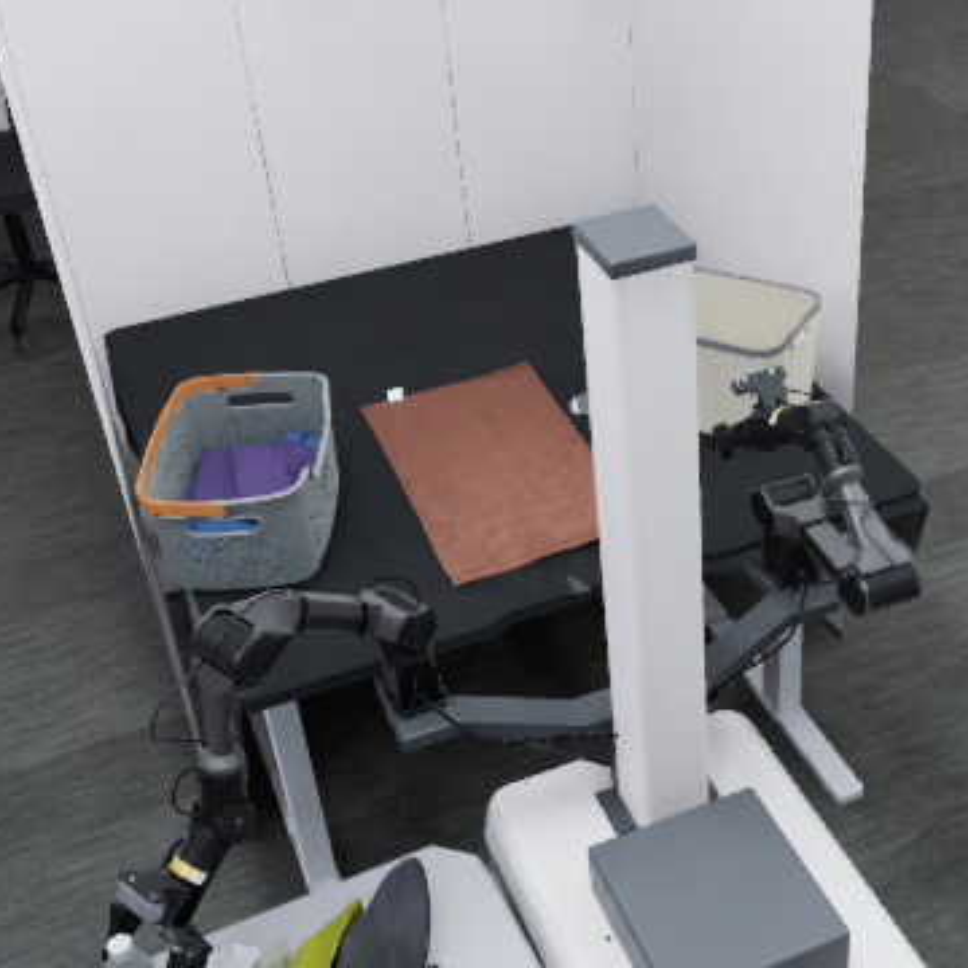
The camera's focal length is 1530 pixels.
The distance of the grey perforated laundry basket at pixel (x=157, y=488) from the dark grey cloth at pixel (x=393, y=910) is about 0.80 m.
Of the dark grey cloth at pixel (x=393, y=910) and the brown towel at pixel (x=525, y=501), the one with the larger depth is the brown towel.
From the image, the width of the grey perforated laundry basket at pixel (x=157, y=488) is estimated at 0.34 m.
